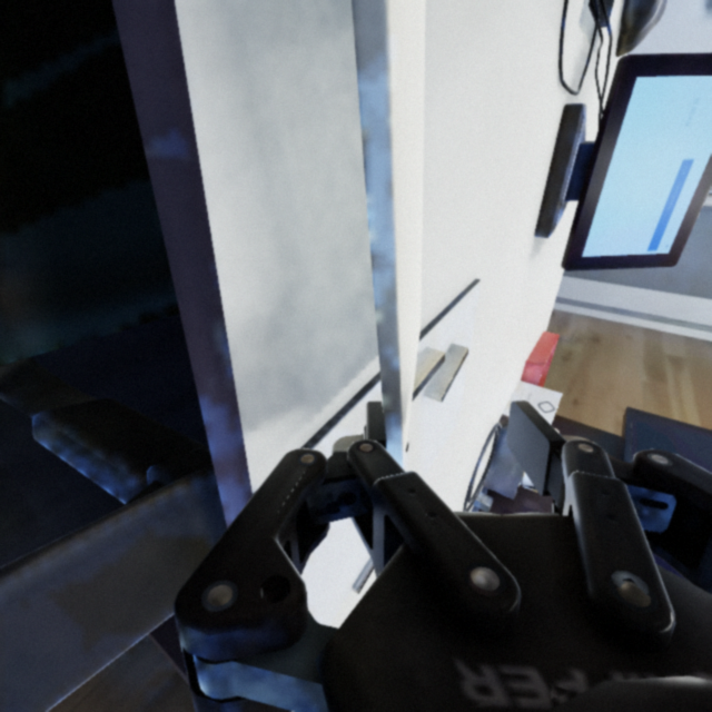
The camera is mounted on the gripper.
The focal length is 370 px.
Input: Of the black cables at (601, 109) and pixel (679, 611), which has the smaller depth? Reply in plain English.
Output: Pixel (679, 611) is closest.
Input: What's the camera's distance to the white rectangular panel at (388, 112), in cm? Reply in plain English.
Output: About 9 cm from the camera.
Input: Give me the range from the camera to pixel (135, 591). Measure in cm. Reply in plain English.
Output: Its depth is about 20 cm.
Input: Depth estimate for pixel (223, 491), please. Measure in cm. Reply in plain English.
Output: It's roughly 19 cm from the lens.
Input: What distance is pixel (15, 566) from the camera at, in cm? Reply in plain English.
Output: Depth: 15 cm.
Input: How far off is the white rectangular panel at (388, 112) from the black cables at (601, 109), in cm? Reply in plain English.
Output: Around 72 cm.
